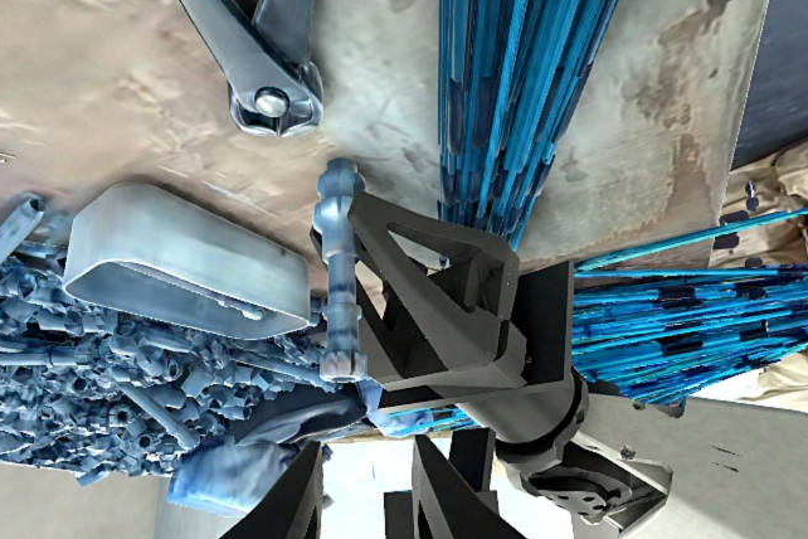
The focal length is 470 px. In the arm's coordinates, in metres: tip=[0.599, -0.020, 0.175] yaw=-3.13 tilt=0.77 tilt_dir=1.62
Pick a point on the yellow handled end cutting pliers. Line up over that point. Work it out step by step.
Yellow handled end cutting pliers: pixel (268, 71)
Spot straight below the gripper: (355, 62)
Offset right in the picture ≈ -0.025 m
Offset up in the picture ≈ 0.012 m
Picture right, in the arm's axes = (cos(yaw), sin(yaw)) = (cos(-3.13), sin(-3.13)) = (-1.000, -0.012)
Picture up, in the arm's axes = (-sin(yaw), cos(yaw)) = (0.012, -1.000)
Move = offset right × picture right + offset up × picture up = -0.025 × (-1.000, -0.012) + 0.012 × (0.012, -1.000) = (0.025, -0.012) m
Goal = tip + move = (0.599, -0.020) + (0.025, -0.012) = (0.624, -0.032) m
Distance to move = √(0.025² + (-0.012)²) = 0.028 m
Lined up before the move (within 0.02 m)? 0.028 ≥ 0.02, so no
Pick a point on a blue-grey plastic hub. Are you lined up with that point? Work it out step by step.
Blue-grey plastic hub: pixel (327, 214)
Spot straight below the gripper: (355, 62)
Offset right in the picture ≈ -0.012 m
Offset up in the picture ≈ -0.043 m
Picture right, in the arm's axes = (cos(yaw), sin(yaw)) = (cos(-3.13), sin(-3.13)) = (-1.000, -0.012)
Picture up, in the arm's axes = (-sin(yaw), cos(yaw)) = (0.012, -1.000)
Move = offset right × picture right + offset up × picture up = -0.012 × (-1.000, -0.012) + (-0.043) × (0.012, -1.000) = (0.011, 0.043) m
Goal = tip + move = (0.599, -0.020) + (0.011, 0.043) = (0.610, 0.023) m
Distance to move = √(0.011² + 0.043²) = 0.044 m
Lined up (within 0.02 m)? 0.044 ≥ 0.02, so no
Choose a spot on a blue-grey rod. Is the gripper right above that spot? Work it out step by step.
Blue-grey rod: pixel (341, 319)
Spot straight below the gripper: (355, 62)
Offset right in the picture ≈ -0.009 m
Offset up in the picture ≈ -0.046 m
Picture right, in the arm's axes = (cos(yaw), sin(yaw)) = (cos(-3.13), sin(-3.13)) = (-1.000, -0.012)
Picture up, in the arm's axes = (-sin(yaw), cos(yaw)) = (0.012, -1.000)
Move = offset right × picture right + offset up × picture up = -0.009 × (-1.000, -0.012) + (-0.046) × (0.012, -1.000) = (0.008, 0.046) m
Goal = tip + move = (0.599, -0.020) + (0.008, 0.046) = (0.607, 0.026) m
Distance to move = √(0.008² + 0.046²) = 0.047 m
Lined up (within 0.02 m)? 0.047 ≥ 0.02, so no
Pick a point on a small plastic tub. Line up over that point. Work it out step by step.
Small plastic tub: pixel (175, 238)
Spot straight below the gripper: (355, 62)
Offset right in the picture ≈ -0.081 m
Offset up in the picture ≈ -0.064 m
Picture right, in the arm's axes = (cos(yaw), sin(yaw)) = (cos(-3.13), sin(-3.13)) = (-1.000, -0.012)
Picture up, in the arm's axes = (-sin(yaw), cos(yaw)) = (0.012, -1.000)
Move = offset right × picture right + offset up × picture up = -0.081 × (-1.000, -0.012) + (-0.064) × (0.012, -1.000) = (0.080, 0.065) m
Goal = tip + move = (0.599, -0.020) + (0.080, 0.065) = (0.679, 0.045) m
Distance to move = √(0.080² + 0.065²) = 0.103 m
Lined up before the move (within 0.02 m)? 0.103 ≥ 0.02, so no
